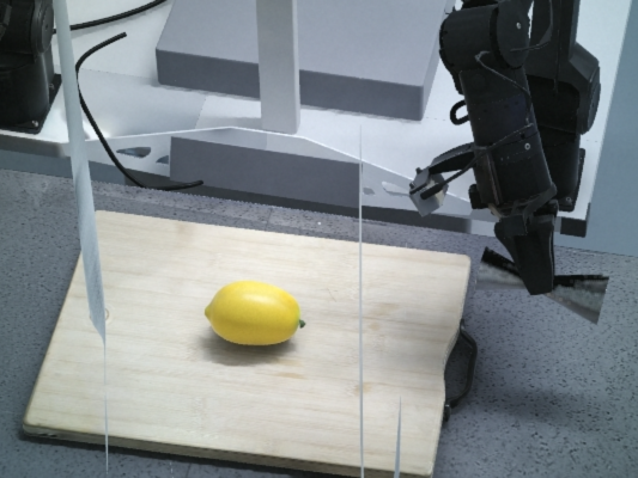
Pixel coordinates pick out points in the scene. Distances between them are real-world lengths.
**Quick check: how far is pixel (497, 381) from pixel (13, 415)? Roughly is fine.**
~0.4 m

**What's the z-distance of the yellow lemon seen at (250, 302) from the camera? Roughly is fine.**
The yellow lemon seen at (250, 302) sits about 2.2 m away.

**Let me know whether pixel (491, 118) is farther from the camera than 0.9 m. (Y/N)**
Y.

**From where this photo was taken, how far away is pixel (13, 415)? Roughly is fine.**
Maybe 2.2 m.

